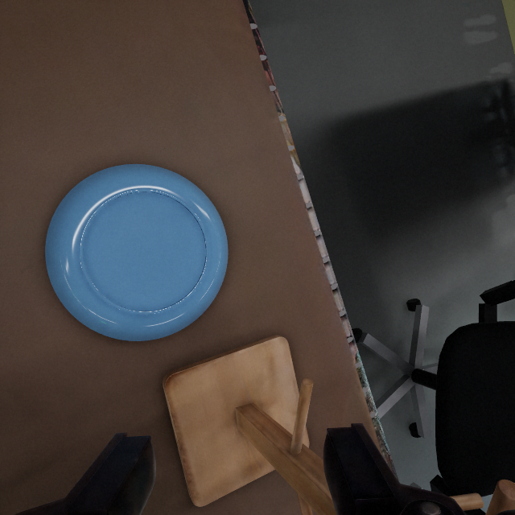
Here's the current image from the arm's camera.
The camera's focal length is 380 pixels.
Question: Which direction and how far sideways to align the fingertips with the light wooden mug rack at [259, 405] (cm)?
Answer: 0.7 to the right

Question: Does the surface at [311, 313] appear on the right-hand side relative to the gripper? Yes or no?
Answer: Yes

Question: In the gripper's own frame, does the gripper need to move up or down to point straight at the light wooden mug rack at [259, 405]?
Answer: down

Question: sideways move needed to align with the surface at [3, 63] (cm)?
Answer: 24.6 to the left

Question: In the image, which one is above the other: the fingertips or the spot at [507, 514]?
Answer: The fingertips

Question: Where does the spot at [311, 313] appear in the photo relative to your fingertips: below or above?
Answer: Above

